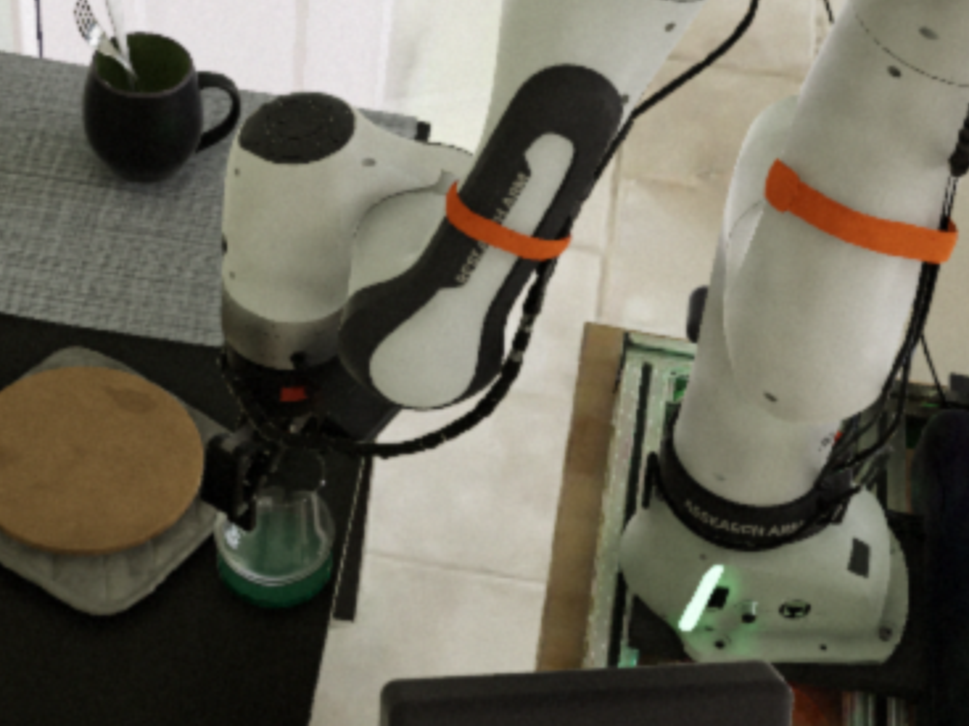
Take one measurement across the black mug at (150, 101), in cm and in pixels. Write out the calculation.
Actual span: about 11.7 cm
Edge pixels: (89, 146), (195, 69)
Span in the image = sqrt((195 - 89)^2 + (146 - 69)^2) = 131 px
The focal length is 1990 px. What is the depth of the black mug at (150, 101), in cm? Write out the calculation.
Depth = focal length * actual span / span in the image = 1990 * 11.7 / 131 = 177.7 cm
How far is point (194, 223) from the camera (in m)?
1.757
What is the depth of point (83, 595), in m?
1.474
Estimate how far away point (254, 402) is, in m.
1.311
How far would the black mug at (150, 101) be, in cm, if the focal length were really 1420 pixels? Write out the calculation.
Depth = focal length * actual span / span in the image = 1420 * 11.7 / 131 = 126.8 cm
